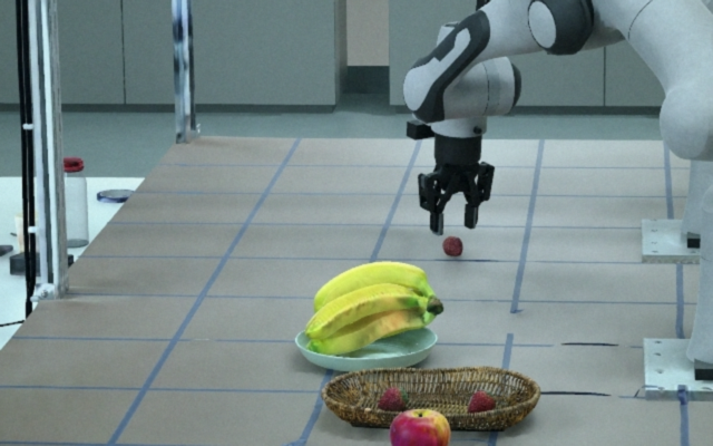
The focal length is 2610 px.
Q1. Camera-to-point (460,118) range?
A1. 4.09m

Q2. Which of the two, point (602,389) or point (269,203), is further from the camera?
A2. Point (269,203)

Q3. Could you tell me how far apart the red strawberry at pixel (396,401) and point (269,203) really are?
A3. 1.29m

Q4. Tell me if the brown wicker basket at pixel (504,409) is beyond 5m from the camera.
A4. No

Q5. the depth at the red strawberry at pixel (396,401)?
A5. 3.35m

Q6. Judge whether point (621,219) lies more than 6m away from the camera.
A6. No

Q7. camera to point (289,325) distance pls
A7. 3.81m

